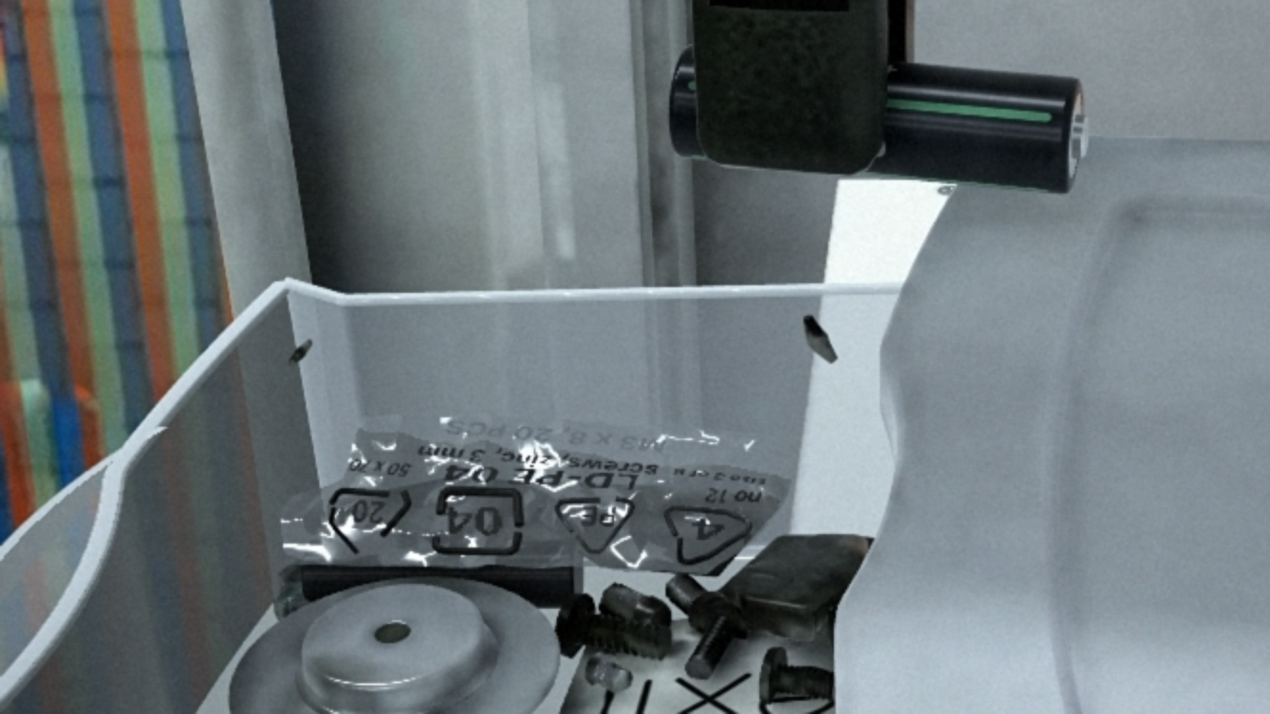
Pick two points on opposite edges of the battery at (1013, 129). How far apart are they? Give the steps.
Real size: about 2.4 cm
Endpoints: (883, 117), (1087, 137)
Size in the image = sqrt((1087 - 883)^2 + (137 - 117)^2) = 205 px
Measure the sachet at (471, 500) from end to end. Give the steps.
Real size: about 7.1 cm
Endpoints: (284, 495), (778, 509)
Size in the image = sqrt((778 - 284)^2 + (509 - 495)^2) = 494 px
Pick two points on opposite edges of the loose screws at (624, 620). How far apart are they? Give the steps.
Real size: about 1.6 cm
Endpoints: (556, 618), (671, 623)
Size in the image = sqrt((671 - 556)^2 + (623 - 618)^2) = 115 px
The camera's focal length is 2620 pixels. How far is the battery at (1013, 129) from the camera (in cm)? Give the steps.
Depth = focal length * real size / size in the image = 2620 * 2.4 / 205 = 30.7 cm
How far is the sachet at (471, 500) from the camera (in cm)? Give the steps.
Depth = focal length * real size / size in the image = 2620 * 7.1 / 494 = 37.7 cm
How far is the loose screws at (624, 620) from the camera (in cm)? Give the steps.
Depth = focal length * real size / size in the image = 2620 * 1.6 / 115 = 36.5 cm
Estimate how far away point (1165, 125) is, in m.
1.466
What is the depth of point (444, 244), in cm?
139.2
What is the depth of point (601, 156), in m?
1.349
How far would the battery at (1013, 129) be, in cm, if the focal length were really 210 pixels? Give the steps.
Depth = focal length * real size / size in the image = 210 * 2.4 / 205 = 2.5 cm
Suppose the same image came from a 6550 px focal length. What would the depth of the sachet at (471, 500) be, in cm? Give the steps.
Depth = focal length * real size / size in the image = 6550 * 7.1 / 494 = 94.1 cm
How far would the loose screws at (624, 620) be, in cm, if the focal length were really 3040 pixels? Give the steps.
Depth = focal length * real size / size in the image = 3040 * 1.6 / 115 = 42.3 cm
